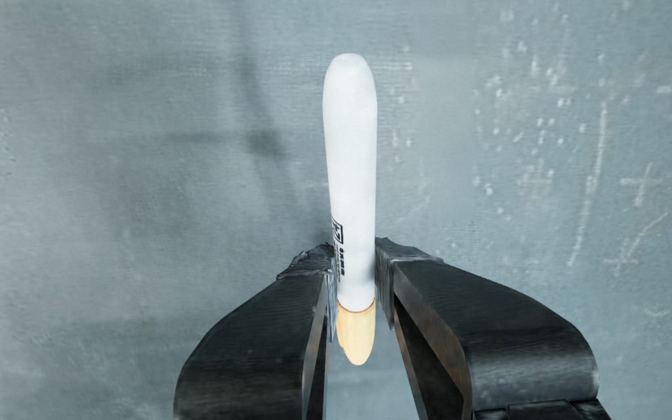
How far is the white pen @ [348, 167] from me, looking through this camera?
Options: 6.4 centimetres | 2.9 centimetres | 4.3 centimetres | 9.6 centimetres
9.6 centimetres
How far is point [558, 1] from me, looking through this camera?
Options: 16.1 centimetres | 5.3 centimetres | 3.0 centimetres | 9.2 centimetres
16.1 centimetres
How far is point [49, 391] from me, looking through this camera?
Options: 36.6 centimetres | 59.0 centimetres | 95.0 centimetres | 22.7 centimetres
22.7 centimetres
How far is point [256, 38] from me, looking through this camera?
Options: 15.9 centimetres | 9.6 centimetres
15.9 centimetres
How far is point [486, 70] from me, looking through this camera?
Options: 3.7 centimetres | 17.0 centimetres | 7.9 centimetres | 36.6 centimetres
17.0 centimetres
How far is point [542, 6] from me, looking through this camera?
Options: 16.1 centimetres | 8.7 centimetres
16.1 centimetres
